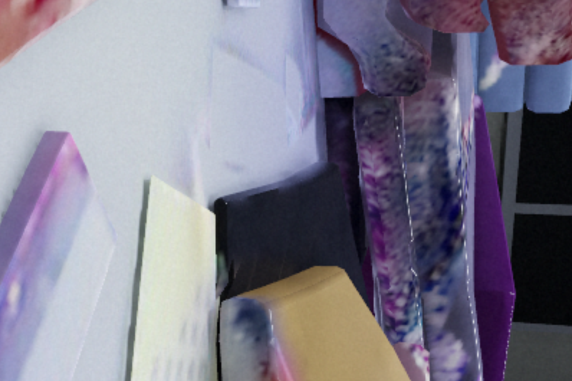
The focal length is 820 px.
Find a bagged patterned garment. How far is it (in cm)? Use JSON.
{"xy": [394, 304], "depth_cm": 65.9}
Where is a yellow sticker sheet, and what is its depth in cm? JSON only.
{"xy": [173, 309], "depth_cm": 29.1}
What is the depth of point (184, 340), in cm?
30.5
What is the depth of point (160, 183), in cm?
27.4
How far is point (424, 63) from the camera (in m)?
0.549
